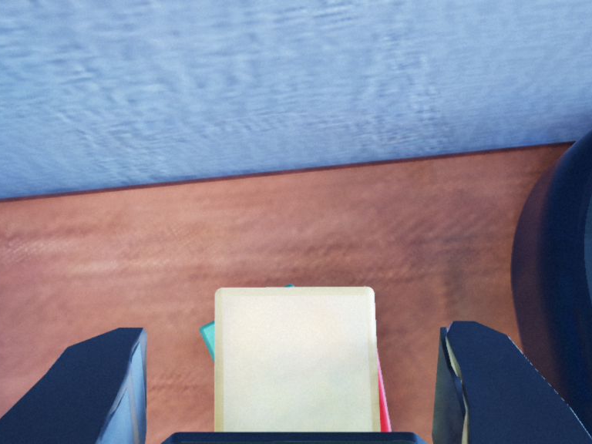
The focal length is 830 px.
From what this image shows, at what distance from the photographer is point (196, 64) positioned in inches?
7.61

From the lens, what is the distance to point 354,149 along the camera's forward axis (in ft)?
0.899

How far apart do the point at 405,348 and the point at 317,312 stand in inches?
4.79

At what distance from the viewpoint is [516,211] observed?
27.4 centimetres

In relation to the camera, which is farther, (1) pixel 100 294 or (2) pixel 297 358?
(1) pixel 100 294

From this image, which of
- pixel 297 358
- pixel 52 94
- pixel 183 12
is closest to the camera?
pixel 297 358

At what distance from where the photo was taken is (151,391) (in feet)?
0.853

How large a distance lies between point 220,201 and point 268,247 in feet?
0.073

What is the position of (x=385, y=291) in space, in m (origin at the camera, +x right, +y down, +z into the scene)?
(0.029, 0.022, 0.267)

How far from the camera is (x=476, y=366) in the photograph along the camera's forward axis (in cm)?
13.3

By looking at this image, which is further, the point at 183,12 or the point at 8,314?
the point at 8,314

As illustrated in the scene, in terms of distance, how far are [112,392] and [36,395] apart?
0.037 ft

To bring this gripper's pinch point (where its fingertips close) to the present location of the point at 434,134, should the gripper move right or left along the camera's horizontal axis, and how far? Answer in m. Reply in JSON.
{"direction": "right", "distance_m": 0.046}

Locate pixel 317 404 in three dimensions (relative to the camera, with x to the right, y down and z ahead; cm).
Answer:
(0.4, 3.2, 14.5)

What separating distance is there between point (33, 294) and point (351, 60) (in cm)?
13.3

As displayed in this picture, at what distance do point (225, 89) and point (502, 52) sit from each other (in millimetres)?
70

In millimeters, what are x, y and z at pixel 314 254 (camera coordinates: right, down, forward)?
(6, 11, 270)

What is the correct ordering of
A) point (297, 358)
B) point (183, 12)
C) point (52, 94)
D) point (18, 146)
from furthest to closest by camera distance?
1. point (18, 146)
2. point (52, 94)
3. point (183, 12)
4. point (297, 358)

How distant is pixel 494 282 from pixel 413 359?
0.120 ft

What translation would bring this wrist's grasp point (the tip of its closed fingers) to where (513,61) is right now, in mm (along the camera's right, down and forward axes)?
(57, -68, 61)

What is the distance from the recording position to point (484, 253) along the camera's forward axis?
27.0 centimetres

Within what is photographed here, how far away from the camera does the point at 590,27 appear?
0.197 metres

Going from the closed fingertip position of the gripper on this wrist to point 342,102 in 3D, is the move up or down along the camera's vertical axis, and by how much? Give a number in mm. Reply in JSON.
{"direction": "up", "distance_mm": 60}

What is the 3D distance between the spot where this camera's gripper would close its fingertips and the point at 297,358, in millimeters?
6

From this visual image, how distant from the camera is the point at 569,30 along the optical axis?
197mm

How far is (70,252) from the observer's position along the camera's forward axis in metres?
0.269
